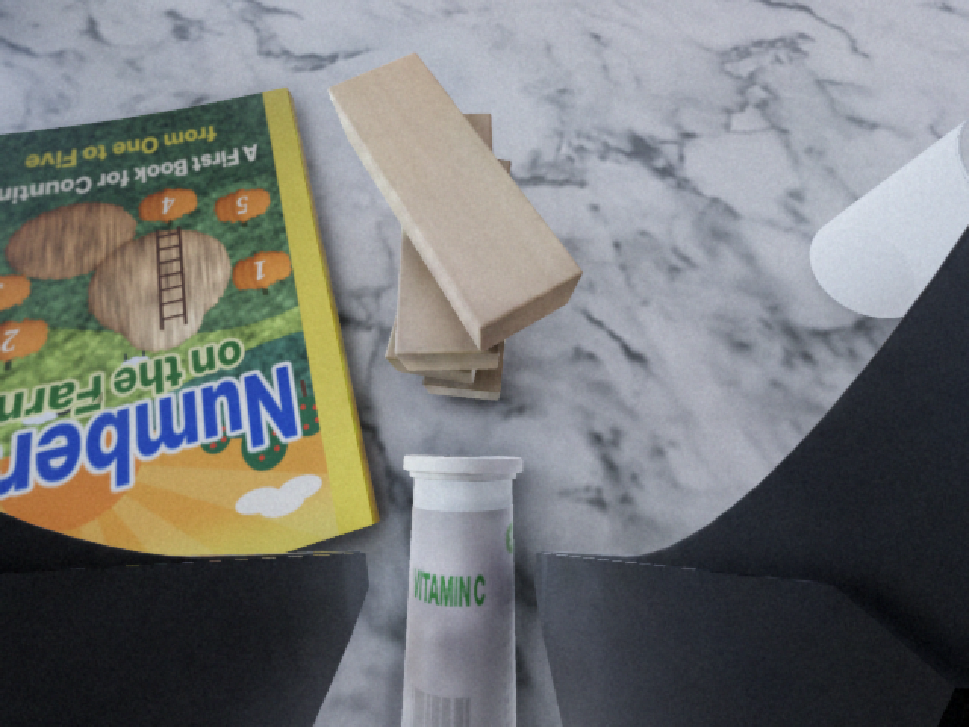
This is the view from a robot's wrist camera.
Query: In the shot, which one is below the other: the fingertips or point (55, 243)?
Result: The fingertips
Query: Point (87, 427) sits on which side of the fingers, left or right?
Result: Left
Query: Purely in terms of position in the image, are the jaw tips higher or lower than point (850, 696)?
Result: Higher
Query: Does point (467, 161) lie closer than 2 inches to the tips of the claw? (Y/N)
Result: N
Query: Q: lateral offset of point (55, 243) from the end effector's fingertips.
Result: 6.0 inches left
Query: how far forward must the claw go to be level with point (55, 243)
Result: ~2.4 inches
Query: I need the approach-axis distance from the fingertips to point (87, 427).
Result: ~1.0 inches
